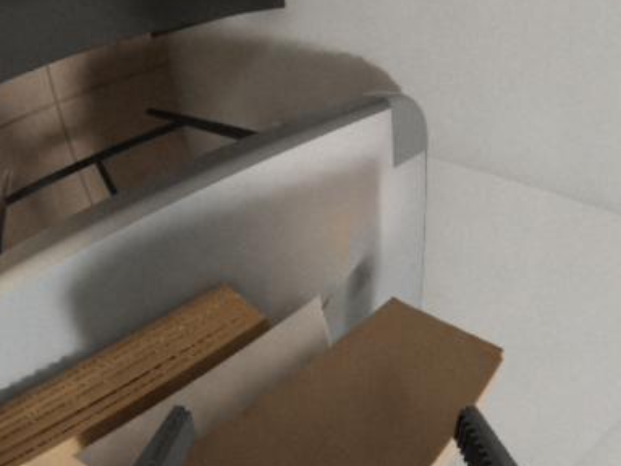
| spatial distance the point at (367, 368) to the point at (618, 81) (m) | 0.365 |
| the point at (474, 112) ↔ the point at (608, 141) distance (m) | 0.173 |
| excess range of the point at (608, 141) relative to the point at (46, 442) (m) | 0.130 |
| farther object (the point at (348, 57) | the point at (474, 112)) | point at (348, 57) |
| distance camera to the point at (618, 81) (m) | 0.262 |
